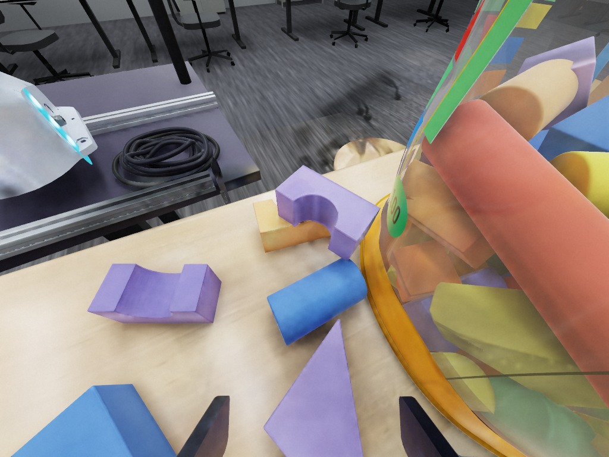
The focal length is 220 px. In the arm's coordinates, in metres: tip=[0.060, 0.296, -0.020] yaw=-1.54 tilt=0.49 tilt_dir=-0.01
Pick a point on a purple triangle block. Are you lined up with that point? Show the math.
Purple triangle block: at (320, 415)
Where the gripper would land: (311, 398)
Gap right in the picture ≈ 0.005 m
Gap up in the picture ≈ -0.008 m
Picture right, in the arm's axes = (cos(yaw), sin(yaw)) = (cos(-1.54), sin(-1.54)) = (0.031, -1.000)
Picture up, in the arm's axes = (-sin(yaw), cos(yaw)) = (1.000, 0.031)
Move = gap right × picture right + gap up × picture up = 0.005 × (0.031, -1.000) + (-0.008) × (1.000, 0.031) = (-0.008, -0.005) m
New position = tip + move = (0.060, 0.296) + (-0.008, -0.005) = (0.052, 0.291) m
Distance to move = √((-0.008)² + (-0.005)²) = 0.009 m
Lined up (within 0.02 m)? 0.009 < 0.02, so yes
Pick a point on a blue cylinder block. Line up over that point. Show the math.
Blue cylinder block: at (325, 296)
Where the gripper would land: (311, 398)
Gap right in the picture ≈ 0.011 m
Gap up in the picture ≈ 0.060 m
Picture right, in the arm's axes = (cos(yaw), sin(yaw)) = (cos(-1.54), sin(-1.54)) = (0.031, -1.000)
Picture up, in the arm's axes = (-sin(yaw), cos(yaw)) = (1.000, 0.031)
Move = gap right × picture right + gap up × picture up = 0.011 × (0.031, -1.000) + 0.060 × (1.000, 0.031) = (0.060, -0.009) m
New position = tip + move = (0.060, 0.296) + (0.060, -0.009) = (0.120, 0.287) m
Distance to move = √(0.060² + (-0.009)²) = 0.061 m
Lined up already (within 0.02 m)? 0.061 ≥ 0.02, so no
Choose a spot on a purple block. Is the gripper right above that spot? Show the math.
Purple block: at (308, 204)
Where the gripper would land: (311, 398)
Gap right in the picture ≈ -0.002 m
Gap up in the picture ≈ 0.130 m
Picture right, in the arm's axes = (cos(yaw), sin(yaw)) = (cos(-1.54), sin(-1.54)) = (0.031, -1.000)
Picture up, in the arm's axes = (-sin(yaw), cos(yaw)) = (1.000, 0.031)
Move = gap right × picture right + gap up × picture up = -0.002 × (0.031, -1.000) + 0.130 × (1.000, 0.031) = (0.130, 0.006) m
New position = tip + move = (0.060, 0.296) + (0.130, 0.006) = (0.190, 0.302) m
Distance to move = √(0.130² + 0.006²) = 0.130 m
Lined up (within 0.02 m)? 0.130 ≥ 0.02, so no
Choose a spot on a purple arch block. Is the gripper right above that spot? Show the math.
Purple arch block: at (199, 296)
Where the gripper would land: (311, 398)
Gap right in the picture ≈ -0.081 m
Gap up in the picture ≈ 0.059 m
Picture right, in the arm's axes = (cos(yaw), sin(yaw)) = (cos(-1.54), sin(-1.54)) = (0.031, -1.000)
Picture up, in the arm's axes = (-sin(yaw), cos(yaw)) = (1.000, 0.031)
Move = gap right × picture right + gap up × picture up = -0.081 × (0.031, -1.000) + 0.059 × (1.000, 0.031) = (0.056, 0.083) m
New position = tip + move = (0.060, 0.296) + (0.056, 0.083) = (0.116, 0.379) m
Distance to move = √(0.056² + 0.083²) = 0.100 m
Lined up (within 0.02 m)? 0.100 ≥ 0.02, so no
